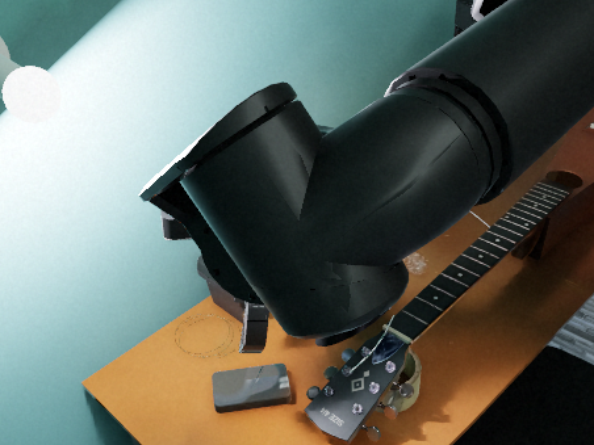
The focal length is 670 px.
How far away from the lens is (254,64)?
3.136ft

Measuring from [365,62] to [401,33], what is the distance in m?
0.099

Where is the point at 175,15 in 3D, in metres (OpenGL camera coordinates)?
(-0.148, 0.252, -0.822)

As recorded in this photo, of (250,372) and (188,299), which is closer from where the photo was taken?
(250,372)

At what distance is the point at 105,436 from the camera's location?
103.4 centimetres

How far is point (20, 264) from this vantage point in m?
0.794

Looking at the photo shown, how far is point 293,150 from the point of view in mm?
327

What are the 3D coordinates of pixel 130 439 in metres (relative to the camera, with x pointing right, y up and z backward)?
(-0.274, -0.358, -1.083)

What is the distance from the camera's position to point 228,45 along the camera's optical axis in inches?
35.61

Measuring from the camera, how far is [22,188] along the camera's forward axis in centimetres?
75.7

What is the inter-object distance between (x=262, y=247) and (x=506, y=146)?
0.436ft

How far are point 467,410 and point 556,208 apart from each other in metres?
0.387

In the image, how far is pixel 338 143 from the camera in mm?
329

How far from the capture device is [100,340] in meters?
0.943

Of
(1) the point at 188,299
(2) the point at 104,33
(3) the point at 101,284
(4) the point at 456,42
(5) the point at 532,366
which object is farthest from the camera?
(5) the point at 532,366

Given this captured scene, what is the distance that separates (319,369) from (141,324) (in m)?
0.276

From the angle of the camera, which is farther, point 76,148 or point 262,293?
point 76,148

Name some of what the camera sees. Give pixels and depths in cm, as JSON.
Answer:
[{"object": "dark grey rectangular block", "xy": [270, 377], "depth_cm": 91.8}, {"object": "acoustic guitar", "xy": [568, 179], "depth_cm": 130.3}]
